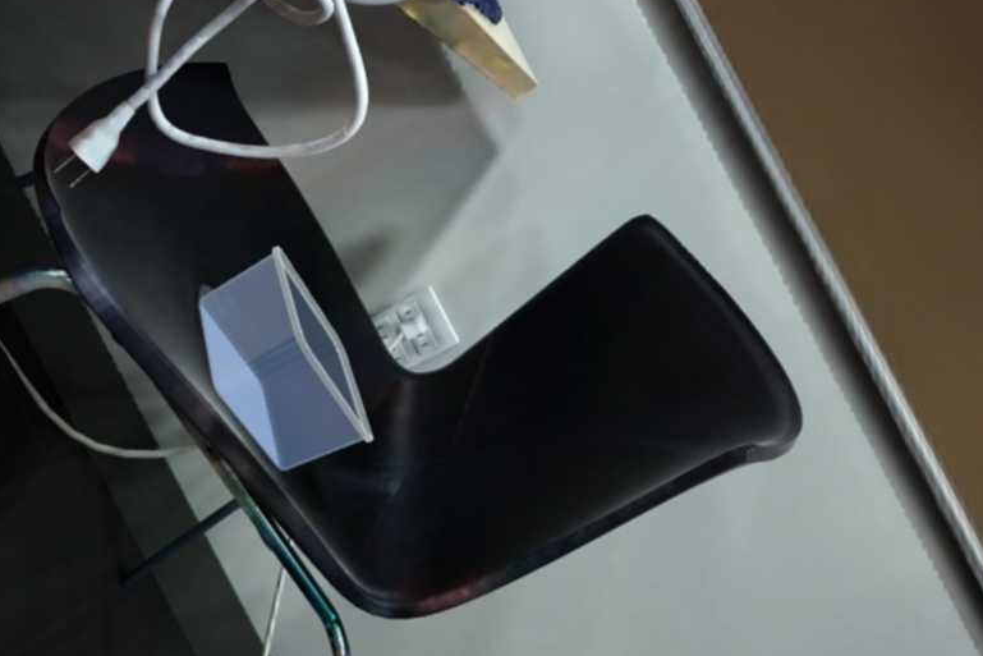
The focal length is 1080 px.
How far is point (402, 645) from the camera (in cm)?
136.1
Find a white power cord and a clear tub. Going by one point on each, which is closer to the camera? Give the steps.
White power cord: at (95, 134), depth ≈ 57.6 cm
Clear tub: at (285, 353), depth ≈ 78.4 cm
Depths: 57.6 < 78.4
Answer: white power cord
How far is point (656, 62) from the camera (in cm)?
121.6
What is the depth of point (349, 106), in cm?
130.1
